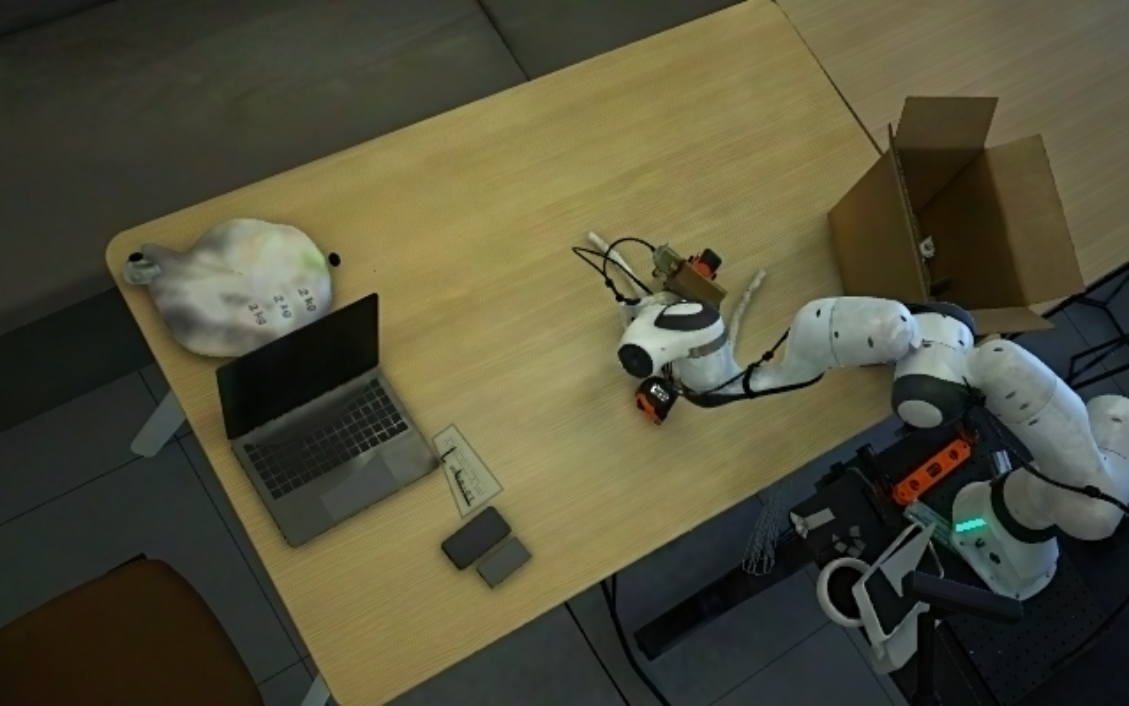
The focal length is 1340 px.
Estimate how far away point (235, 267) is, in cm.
225.4
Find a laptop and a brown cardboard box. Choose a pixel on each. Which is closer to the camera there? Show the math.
Laptop: pixel (321, 468), depth ≈ 221.0 cm
Brown cardboard box: pixel (944, 166), depth ≈ 257.2 cm
Comparison: 221.0 < 257.2
Closer: laptop
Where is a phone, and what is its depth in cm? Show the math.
Pixel: (478, 542)
Edges: (450, 558), (502, 517)
Span in pixels = √((502 - 450)² + (558 - 517)²) = 66 px
Real span ≈ 11.5 cm
Depth = focal length × real span / span in pixels = 1340 × 11.5 / 66 = 233.5 cm
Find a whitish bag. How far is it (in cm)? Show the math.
Pixel: (233, 292)
Edges: (159, 309), (326, 263)
Span in pixels = √((326 - 159)² + (309 - 263)²) = 173 px
Real span ≈ 29.0 cm
Depth = focal length × real span / span in pixels = 1340 × 29.0 / 173 = 224.6 cm
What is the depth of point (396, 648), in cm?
214.5
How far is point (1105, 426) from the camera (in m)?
2.133
